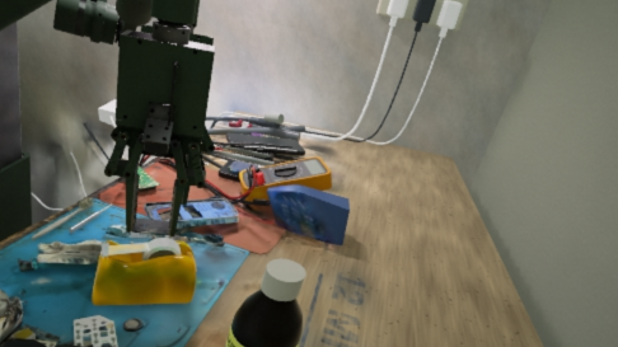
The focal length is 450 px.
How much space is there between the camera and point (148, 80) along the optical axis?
1.491ft

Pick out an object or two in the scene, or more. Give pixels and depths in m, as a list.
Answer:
- blue angular block (296, 207): 0.685 m
- yellow tape dispenser (171, 275): 0.473 m
- dark bottle (266, 331): 0.322 m

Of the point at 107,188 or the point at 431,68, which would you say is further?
the point at 431,68

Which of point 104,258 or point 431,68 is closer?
point 104,258

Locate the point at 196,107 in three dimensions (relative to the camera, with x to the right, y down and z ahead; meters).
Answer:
(-0.120, -0.070, 0.474)

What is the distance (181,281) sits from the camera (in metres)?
0.479

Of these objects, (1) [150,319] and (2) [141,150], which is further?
(2) [141,150]

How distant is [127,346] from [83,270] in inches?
5.11

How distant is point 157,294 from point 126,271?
0.137 feet

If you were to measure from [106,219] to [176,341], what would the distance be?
0.244 meters

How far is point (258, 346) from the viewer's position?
0.324 m

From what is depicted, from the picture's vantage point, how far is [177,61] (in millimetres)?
452

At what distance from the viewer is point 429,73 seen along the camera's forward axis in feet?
3.681

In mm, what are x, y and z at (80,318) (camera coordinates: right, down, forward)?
(-225, 143, 433)

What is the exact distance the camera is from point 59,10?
0.765m

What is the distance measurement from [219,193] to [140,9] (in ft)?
1.060

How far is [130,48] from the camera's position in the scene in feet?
1.442

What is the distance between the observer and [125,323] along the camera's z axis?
43.6 centimetres
